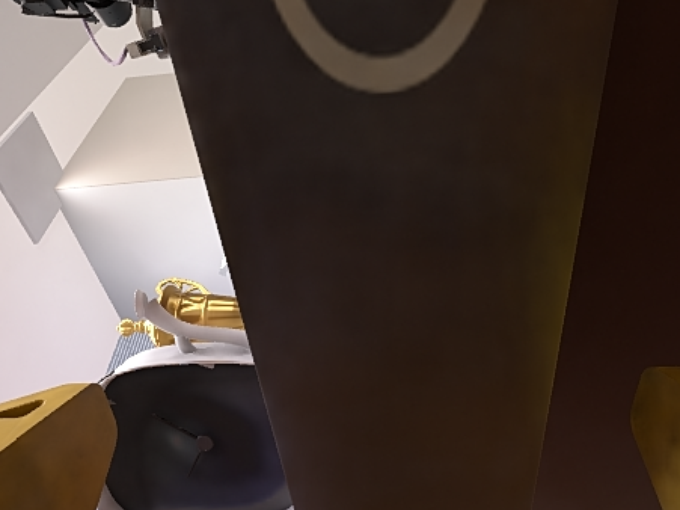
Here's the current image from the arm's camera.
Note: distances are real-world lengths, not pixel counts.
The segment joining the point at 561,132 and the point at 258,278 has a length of 1.4 inches.
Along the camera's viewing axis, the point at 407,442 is 3.1 inches out.
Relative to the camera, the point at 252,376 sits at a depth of 17.1 inches.
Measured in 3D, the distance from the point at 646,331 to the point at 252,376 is 12.8 inches.
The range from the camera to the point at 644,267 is 5.7 inches.
